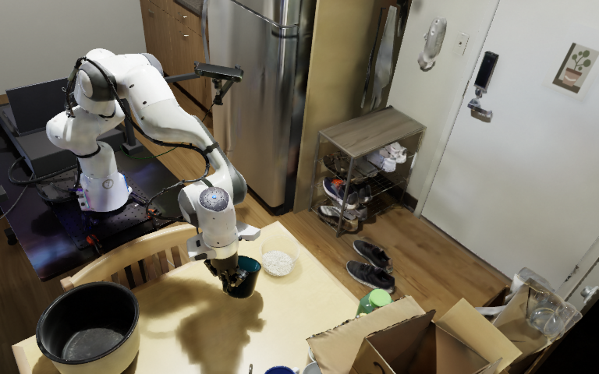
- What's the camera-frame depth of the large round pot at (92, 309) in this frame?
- approximately 4.0 ft
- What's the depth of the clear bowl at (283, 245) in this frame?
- approximately 4.9 ft
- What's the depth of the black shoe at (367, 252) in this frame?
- approximately 8.3 ft
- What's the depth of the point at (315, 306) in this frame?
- approximately 4.4 ft
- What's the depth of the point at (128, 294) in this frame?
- approximately 3.8 ft
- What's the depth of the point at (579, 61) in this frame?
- approximately 6.0 ft
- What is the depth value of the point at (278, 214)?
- approximately 9.1 ft
